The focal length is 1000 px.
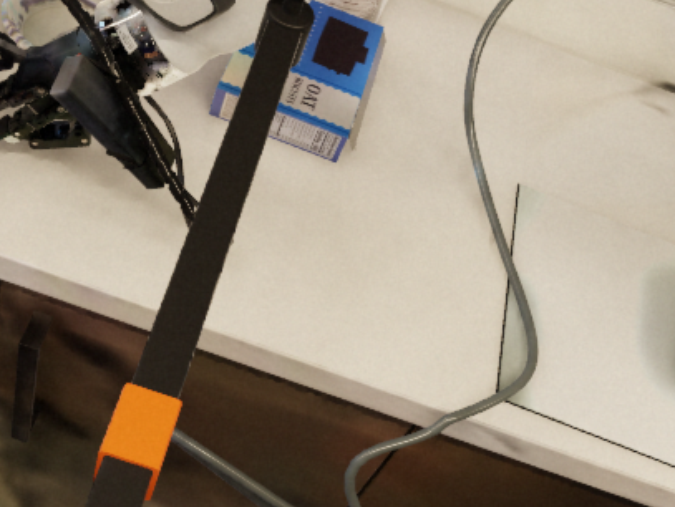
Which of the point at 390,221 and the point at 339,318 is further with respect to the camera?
the point at 390,221

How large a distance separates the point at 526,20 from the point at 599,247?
340 mm

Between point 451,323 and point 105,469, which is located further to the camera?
point 451,323

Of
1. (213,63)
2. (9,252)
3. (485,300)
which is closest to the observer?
(9,252)

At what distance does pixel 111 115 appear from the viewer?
80.9 cm

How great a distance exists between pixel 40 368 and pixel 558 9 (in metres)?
0.765

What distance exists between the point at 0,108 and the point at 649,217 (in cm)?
73.1

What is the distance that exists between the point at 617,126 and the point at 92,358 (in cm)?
69.8

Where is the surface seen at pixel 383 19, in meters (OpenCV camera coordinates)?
(0.055, -0.288, 1.269)

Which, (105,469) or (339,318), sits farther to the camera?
(339,318)

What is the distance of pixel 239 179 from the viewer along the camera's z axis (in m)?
0.448

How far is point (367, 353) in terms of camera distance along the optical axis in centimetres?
95.4

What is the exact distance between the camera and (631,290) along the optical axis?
1108 mm

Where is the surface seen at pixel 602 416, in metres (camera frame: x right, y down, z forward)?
(0.257, 0.160, 0.991)

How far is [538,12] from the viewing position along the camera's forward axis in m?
1.299

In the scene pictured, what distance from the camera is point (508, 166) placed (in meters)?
1.174

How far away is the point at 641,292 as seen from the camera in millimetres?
1111

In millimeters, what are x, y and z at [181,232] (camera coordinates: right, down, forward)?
(-153, -20, 974)

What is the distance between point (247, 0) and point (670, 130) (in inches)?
27.76

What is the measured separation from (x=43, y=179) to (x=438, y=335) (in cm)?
41.6

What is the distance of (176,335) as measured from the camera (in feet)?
1.276

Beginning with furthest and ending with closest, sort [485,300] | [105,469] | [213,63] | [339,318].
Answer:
[213,63] > [485,300] > [339,318] > [105,469]

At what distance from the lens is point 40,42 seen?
3.510ft
